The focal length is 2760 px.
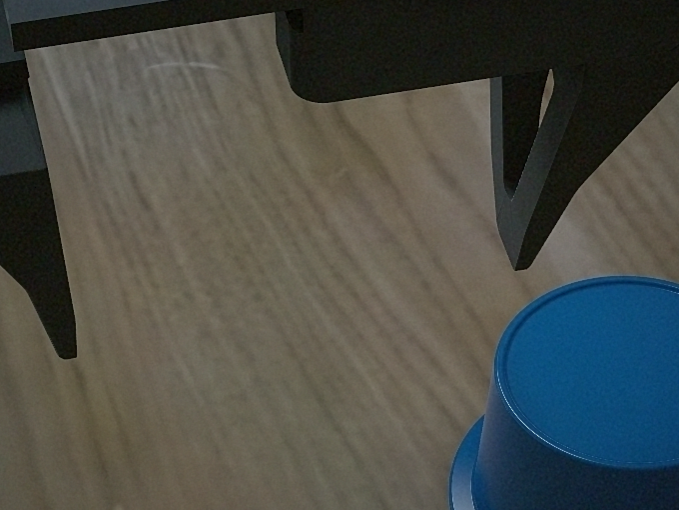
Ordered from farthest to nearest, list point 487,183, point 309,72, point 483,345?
point 487,183 > point 483,345 > point 309,72

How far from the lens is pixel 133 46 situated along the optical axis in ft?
2.577

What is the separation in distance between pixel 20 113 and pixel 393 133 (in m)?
0.286

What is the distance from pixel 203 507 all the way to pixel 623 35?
0.216 meters

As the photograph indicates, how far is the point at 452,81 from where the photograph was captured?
479mm

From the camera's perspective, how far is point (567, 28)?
0.479 metres

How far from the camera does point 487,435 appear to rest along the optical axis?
0.631m

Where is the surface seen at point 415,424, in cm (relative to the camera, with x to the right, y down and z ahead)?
(1.9, 4.1, 67.5)

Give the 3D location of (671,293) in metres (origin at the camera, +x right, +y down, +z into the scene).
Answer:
(0.077, 0.009, 0.642)

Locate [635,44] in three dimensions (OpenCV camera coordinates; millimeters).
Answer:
(52, -37, 483)

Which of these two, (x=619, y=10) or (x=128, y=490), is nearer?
(x=619, y=10)

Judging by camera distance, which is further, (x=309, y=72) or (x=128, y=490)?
(x=128, y=490)

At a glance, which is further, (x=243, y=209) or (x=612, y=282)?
(x=243, y=209)

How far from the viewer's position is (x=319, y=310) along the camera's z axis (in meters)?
0.705

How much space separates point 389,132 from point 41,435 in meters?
0.142

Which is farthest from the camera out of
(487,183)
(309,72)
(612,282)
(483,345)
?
(487,183)

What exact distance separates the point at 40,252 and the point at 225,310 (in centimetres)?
21.5

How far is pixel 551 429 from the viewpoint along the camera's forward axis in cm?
61.0

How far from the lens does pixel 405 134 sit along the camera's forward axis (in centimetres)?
75.5

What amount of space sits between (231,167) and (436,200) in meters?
0.057

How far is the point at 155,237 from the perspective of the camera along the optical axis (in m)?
0.726

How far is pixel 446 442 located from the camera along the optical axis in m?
0.671

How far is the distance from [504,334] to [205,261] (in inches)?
4.54
